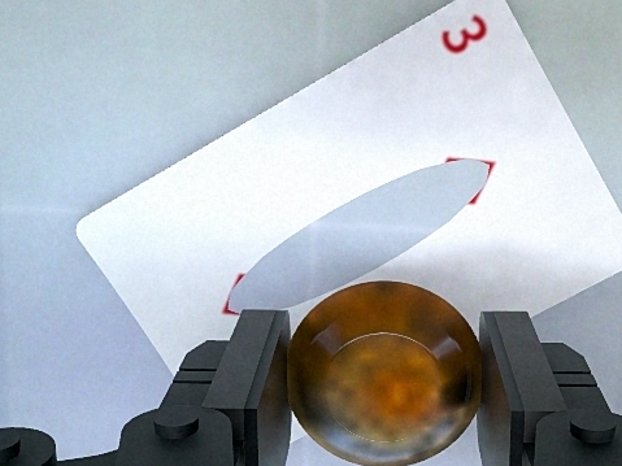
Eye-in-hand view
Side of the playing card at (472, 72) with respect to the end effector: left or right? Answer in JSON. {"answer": "right"}
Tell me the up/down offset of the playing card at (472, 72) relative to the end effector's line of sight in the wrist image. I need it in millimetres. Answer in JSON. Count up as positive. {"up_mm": 42}
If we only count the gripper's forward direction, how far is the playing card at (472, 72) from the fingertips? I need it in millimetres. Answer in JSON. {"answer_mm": 39}
